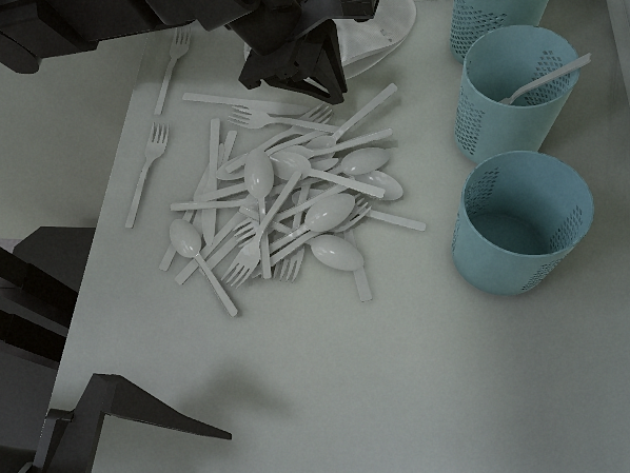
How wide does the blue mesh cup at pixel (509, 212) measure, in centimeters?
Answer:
12.7 cm
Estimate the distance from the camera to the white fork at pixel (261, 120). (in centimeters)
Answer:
61.9 cm
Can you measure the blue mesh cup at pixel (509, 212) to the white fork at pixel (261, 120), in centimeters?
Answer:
28.4 cm
